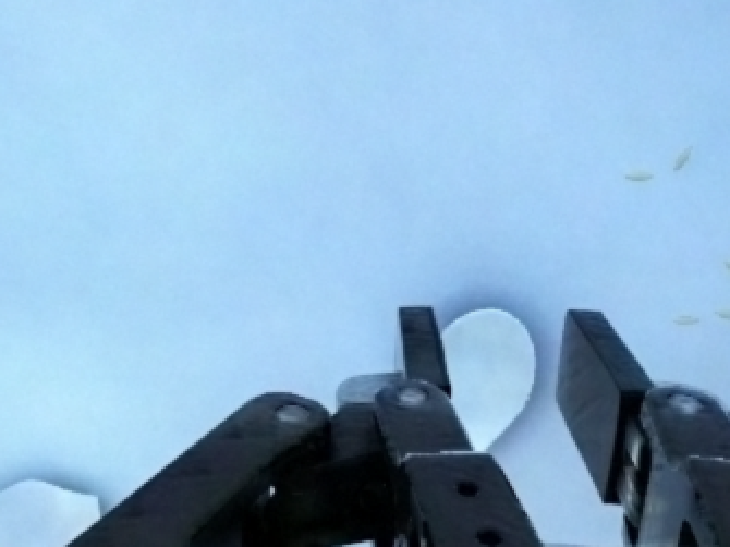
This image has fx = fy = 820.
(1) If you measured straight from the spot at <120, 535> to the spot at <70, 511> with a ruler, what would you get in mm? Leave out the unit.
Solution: 180
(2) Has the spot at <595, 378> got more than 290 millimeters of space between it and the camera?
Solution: No.
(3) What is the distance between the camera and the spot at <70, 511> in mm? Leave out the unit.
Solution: 255
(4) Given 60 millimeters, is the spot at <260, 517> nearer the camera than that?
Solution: No.
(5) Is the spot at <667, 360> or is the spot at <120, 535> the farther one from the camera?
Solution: spot at <667, 360>
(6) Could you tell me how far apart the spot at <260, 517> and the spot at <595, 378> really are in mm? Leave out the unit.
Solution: 65
